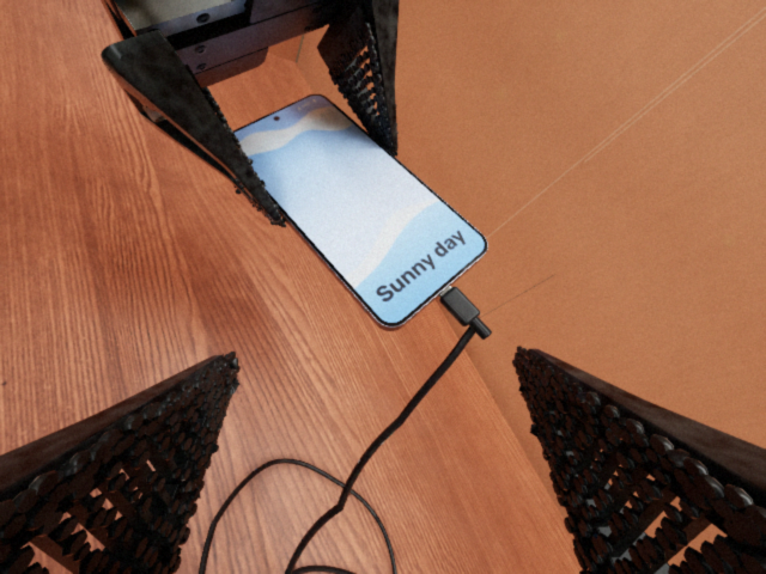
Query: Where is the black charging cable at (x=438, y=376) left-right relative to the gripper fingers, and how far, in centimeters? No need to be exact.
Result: right: 3 centimeters
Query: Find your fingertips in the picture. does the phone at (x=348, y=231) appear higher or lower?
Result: higher
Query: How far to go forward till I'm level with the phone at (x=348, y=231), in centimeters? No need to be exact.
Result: 8 centimeters
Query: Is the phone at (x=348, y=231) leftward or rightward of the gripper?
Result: left
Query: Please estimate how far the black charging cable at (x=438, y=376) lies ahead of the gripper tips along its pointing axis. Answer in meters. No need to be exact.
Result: 0.03 meters
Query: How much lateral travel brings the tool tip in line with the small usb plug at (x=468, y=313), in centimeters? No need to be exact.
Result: right: 4 centimeters
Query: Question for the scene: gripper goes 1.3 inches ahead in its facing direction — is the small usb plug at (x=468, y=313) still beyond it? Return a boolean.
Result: true
